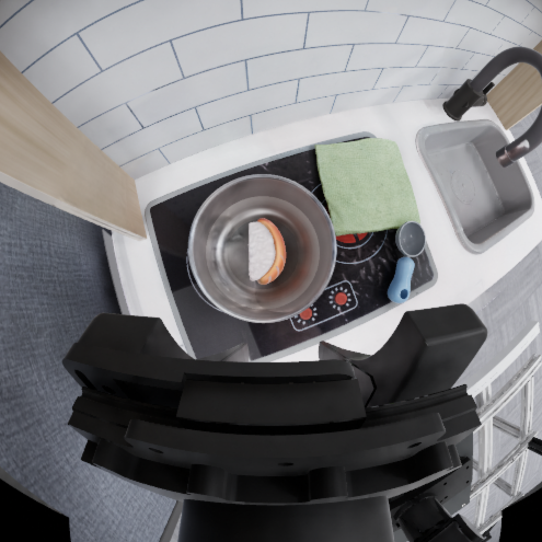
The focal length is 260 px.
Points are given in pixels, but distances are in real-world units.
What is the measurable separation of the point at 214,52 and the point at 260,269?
177 millimetres

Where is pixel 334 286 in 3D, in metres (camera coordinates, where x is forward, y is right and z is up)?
(0.243, 0.062, -0.015)

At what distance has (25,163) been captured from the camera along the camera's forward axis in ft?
0.274

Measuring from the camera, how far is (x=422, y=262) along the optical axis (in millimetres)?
246

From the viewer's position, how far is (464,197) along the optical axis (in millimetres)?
324

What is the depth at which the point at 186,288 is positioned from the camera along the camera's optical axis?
24.1 centimetres

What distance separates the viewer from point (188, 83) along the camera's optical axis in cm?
15.2

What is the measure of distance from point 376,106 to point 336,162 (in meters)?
0.122

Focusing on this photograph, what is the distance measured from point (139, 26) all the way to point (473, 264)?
1.310ft

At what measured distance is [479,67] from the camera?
0.614 ft

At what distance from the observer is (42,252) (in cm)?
20.5

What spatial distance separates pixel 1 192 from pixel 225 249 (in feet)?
0.842

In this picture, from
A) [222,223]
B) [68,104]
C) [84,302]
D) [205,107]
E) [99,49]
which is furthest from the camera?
[84,302]

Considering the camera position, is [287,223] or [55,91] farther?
[287,223]

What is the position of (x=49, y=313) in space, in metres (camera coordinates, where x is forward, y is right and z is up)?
(0.196, -0.233, -0.051)

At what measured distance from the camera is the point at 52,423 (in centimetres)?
14.1

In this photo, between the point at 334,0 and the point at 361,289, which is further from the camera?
the point at 361,289

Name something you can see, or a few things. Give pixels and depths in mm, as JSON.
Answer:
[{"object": "green cloth", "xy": [375, 200], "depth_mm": 239}, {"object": "blue-handled scoop", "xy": [408, 232], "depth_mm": 241}]
